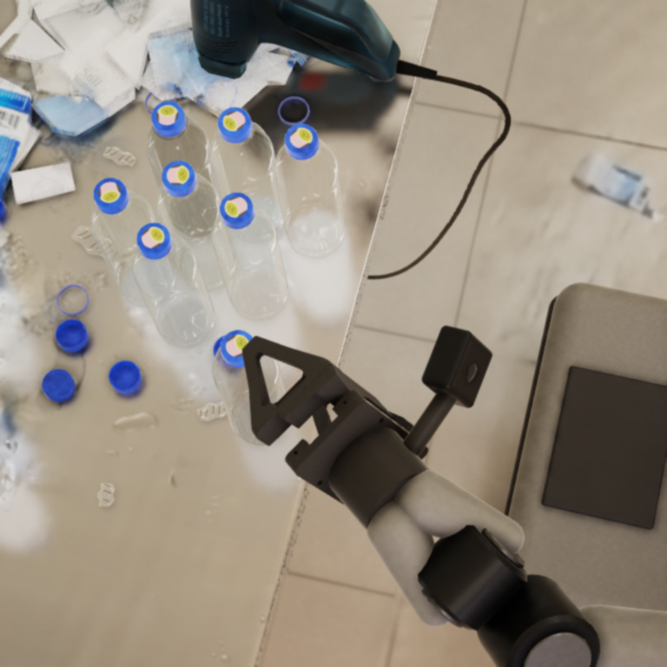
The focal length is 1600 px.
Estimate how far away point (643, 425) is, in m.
2.145
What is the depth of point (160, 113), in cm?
135.2
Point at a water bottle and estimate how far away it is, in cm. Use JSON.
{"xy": [247, 251], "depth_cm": 135.0}
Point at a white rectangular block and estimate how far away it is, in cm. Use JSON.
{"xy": [42, 183], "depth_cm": 155.4}
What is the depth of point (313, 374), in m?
1.017
